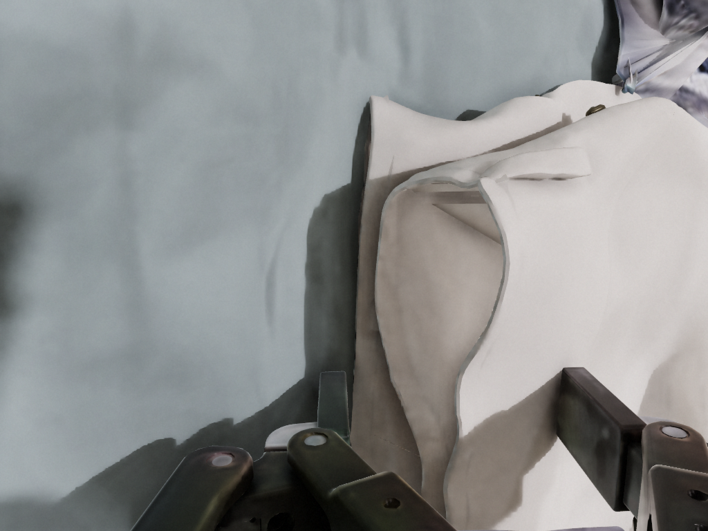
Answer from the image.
Pixel <692, 235> vs pixel <68, 379>, which is nearer the lens?

pixel <68, 379>

From the camera, how far is pixel <361, 217>? (in m)

approximately 0.163 m

Between pixel <285, 284> and pixel <23, 191>, which is at greater depth?

pixel <285, 284>

is pixel <393, 8> further away than 0.3 m from cam
Return a boolean.

false

